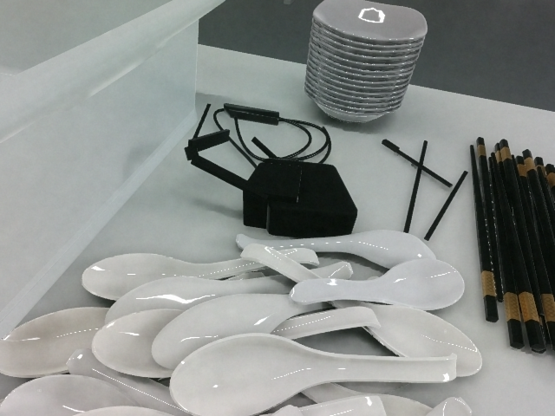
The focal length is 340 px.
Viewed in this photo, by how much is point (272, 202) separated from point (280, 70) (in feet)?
1.120

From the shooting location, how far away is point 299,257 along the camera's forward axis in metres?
0.252

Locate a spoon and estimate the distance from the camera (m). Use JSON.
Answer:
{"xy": [278, 367], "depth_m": 0.180}

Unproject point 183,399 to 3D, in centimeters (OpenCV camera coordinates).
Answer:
(-4.2, 8.5, 15.0)

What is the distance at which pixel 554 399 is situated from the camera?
0.689 ft

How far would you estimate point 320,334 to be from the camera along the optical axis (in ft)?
0.754

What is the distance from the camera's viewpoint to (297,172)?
0.934 ft

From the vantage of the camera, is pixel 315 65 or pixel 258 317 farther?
pixel 315 65

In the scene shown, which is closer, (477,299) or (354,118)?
(477,299)

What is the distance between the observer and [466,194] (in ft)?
1.133

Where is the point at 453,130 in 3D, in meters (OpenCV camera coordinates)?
(0.228, -0.100, 0.435)

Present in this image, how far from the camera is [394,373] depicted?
0.614 ft

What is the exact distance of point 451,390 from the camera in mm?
210

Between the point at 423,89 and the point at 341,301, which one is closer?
the point at 341,301

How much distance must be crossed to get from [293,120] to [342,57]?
91 millimetres

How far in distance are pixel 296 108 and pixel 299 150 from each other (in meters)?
0.103

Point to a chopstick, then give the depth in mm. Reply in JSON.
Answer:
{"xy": [524, 242], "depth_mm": 285}

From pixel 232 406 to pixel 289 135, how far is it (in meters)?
0.303

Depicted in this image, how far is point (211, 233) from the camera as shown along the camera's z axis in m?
0.287
